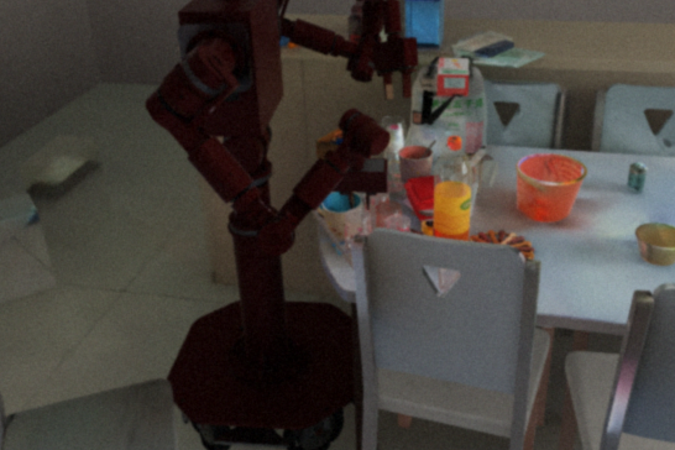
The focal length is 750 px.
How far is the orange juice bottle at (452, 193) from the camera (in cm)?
175.0
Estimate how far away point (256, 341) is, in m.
2.167
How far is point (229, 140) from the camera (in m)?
1.857
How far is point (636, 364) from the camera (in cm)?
139.8
